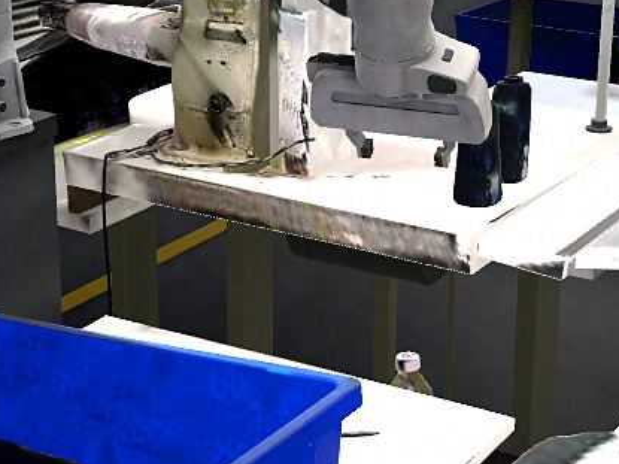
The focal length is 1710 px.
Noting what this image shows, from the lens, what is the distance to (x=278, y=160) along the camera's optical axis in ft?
7.62

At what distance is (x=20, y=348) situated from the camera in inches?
69.30

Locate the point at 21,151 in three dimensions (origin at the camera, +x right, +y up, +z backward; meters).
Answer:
(-0.353, 0.099, -2.106)

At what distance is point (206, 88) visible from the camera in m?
2.32

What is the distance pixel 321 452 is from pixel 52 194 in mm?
722

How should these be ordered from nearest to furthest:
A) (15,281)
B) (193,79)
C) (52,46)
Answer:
(15,281)
(193,79)
(52,46)

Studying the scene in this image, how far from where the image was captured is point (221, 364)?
1.66 m

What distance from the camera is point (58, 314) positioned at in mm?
2230

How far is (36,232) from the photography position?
2159 mm

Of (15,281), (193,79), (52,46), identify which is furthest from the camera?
(52,46)

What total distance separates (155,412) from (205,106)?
71.6 centimetres

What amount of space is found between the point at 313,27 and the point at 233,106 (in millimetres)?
162

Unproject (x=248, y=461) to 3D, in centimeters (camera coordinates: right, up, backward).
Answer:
(-5.1, -19.3, -144.5)

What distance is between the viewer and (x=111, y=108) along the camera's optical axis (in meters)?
2.82

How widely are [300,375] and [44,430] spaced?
1.040 feet

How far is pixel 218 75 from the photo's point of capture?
230.5cm

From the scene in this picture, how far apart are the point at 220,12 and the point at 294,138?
0.638 feet

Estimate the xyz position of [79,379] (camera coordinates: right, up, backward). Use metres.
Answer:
(-0.232, -0.149, -1.738)

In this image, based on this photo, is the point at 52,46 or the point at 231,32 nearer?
the point at 231,32

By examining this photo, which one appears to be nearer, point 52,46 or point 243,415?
point 243,415

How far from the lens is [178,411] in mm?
1697

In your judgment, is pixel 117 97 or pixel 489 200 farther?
pixel 117 97

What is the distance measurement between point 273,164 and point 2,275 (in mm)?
417
